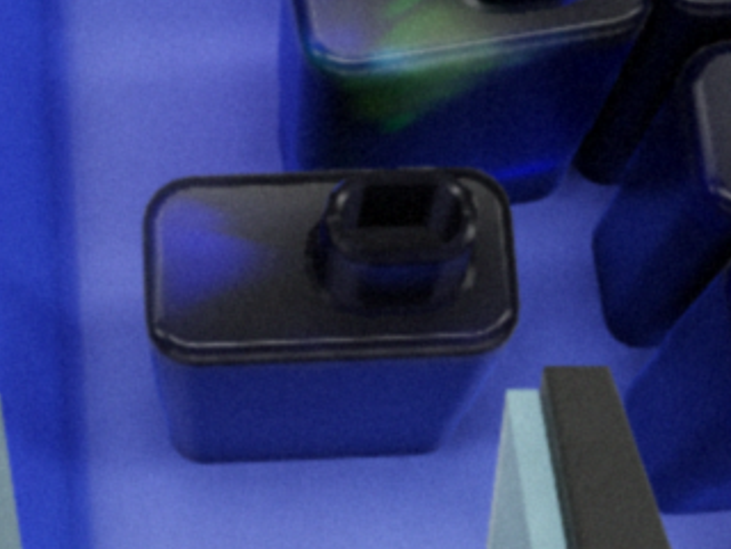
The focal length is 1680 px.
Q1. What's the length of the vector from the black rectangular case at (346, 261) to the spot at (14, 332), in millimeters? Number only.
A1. 63

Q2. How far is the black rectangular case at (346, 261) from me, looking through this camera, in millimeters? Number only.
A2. 180

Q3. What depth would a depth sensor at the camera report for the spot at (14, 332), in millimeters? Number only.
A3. 224

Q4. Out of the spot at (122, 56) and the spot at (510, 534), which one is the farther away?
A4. spot at (122, 56)

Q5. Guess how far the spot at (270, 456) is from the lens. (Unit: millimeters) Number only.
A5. 239

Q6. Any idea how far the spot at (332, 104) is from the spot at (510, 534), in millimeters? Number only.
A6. 112

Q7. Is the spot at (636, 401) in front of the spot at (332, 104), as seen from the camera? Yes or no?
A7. No.

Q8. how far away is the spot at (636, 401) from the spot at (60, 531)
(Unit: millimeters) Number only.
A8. 84

